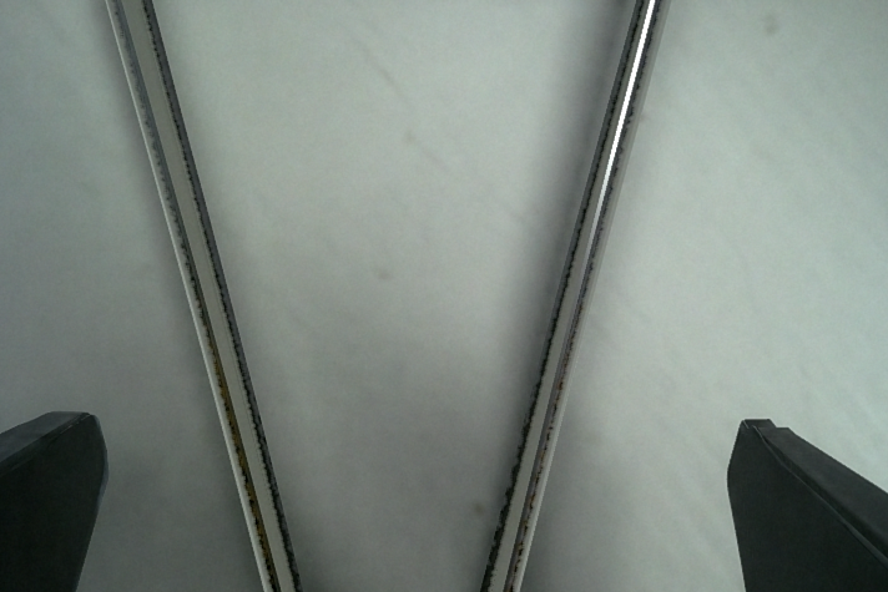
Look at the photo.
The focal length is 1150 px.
Laterally, the spot at pixel 36,165 lies away from the gripper tips by 7.1 centimetres left.
In the gripper's forward direction, the gap from the tips to the spot at pixel 412,279 measures 6.1 centimetres.
The along-axis distance from the fingertips to the spot at pixel 36,165 works out to 7.5 centimetres.
